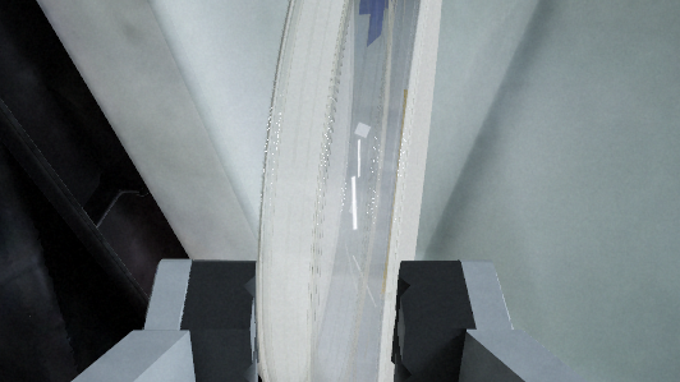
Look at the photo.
[request] please estimate depth for the surface at (58, 134)
[reply] around 0.20 m
[request] how far do the fingers have to go forward to get to the surface at (63, 13)
[reply] around 0.06 m
[request] hmm, the surface at (58, 134)... left of my hand or right?
[reply] left
[request] How big is the sideways gap from the hand to the surface at (63, 13), and which way?
[reply] 0.05 m to the left
